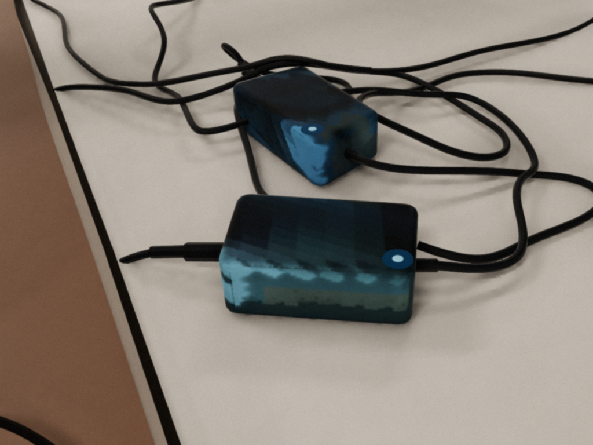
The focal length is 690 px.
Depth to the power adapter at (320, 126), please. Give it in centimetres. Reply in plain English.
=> Looks like 37.2 cm.
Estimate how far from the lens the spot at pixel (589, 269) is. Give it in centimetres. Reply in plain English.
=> I'd estimate 31.4 cm.
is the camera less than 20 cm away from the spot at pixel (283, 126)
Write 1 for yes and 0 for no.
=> 0
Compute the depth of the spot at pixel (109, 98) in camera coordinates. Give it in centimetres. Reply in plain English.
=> Approximately 48.5 cm.
